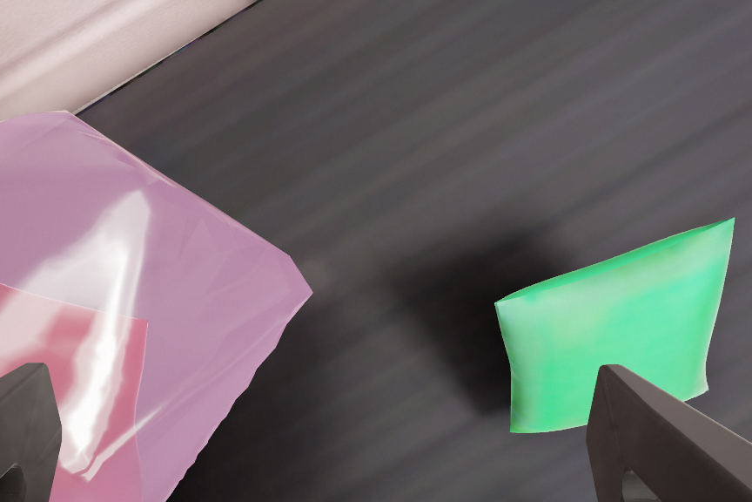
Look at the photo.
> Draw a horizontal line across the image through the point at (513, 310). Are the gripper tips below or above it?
below
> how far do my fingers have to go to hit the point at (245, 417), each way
left by 20 mm, down by 69 mm, forward by 71 mm
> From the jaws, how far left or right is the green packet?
right by 54 mm
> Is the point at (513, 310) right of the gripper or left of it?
right
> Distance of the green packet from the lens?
~154 mm
